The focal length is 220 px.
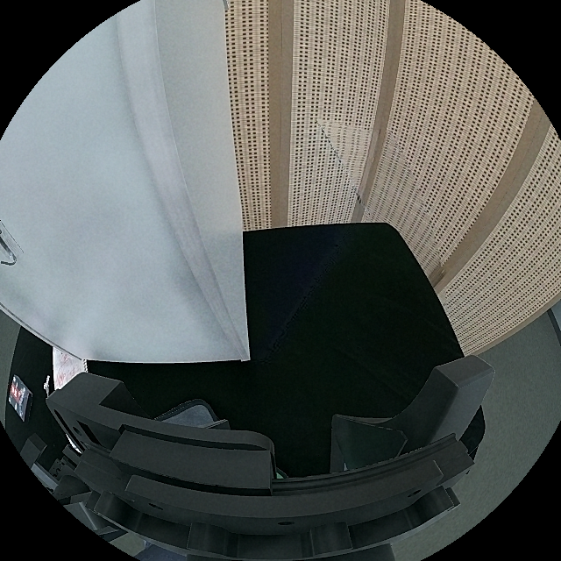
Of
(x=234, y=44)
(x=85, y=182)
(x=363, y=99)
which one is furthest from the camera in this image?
(x=363, y=99)

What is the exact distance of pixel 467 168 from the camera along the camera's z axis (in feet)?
1.416

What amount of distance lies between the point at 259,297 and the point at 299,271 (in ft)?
0.384

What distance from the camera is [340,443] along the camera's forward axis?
108mm

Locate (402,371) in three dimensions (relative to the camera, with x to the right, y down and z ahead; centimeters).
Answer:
(24.7, 18.3, 36.2)

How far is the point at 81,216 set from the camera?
3.38 inches

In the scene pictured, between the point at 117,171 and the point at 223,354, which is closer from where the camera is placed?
the point at 117,171

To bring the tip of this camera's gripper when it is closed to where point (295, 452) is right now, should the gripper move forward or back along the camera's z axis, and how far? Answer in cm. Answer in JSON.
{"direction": "forward", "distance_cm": 15.3}

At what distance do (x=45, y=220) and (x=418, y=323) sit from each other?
23.74 inches

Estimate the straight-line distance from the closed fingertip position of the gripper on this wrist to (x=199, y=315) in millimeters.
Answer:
121

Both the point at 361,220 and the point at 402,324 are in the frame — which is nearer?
the point at 402,324

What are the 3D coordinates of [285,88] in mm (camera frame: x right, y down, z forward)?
(14, -547, 447)

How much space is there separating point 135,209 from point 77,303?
0.496 ft

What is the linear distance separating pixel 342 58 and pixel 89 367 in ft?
3.586

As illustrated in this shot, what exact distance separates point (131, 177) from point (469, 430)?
0.642m

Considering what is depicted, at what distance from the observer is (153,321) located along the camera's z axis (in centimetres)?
19.2

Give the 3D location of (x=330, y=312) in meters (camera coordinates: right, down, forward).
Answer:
(0.105, 0.068, 0.445)

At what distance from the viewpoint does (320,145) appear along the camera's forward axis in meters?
0.642

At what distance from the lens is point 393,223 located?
2.725ft

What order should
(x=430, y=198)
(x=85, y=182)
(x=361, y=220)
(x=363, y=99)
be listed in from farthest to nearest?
(x=361, y=220) > (x=430, y=198) > (x=363, y=99) > (x=85, y=182)

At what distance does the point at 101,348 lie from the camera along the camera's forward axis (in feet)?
0.804

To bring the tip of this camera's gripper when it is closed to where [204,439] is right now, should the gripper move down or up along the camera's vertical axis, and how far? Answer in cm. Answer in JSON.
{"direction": "up", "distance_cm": 7.4}

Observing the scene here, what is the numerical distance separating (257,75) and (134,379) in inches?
31.87

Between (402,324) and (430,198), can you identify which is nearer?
(402,324)

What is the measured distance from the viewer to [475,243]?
52.0 centimetres

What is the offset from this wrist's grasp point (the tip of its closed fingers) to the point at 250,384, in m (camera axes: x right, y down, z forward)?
(-0.055, 0.086, 0.227)

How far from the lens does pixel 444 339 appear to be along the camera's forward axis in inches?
15.55
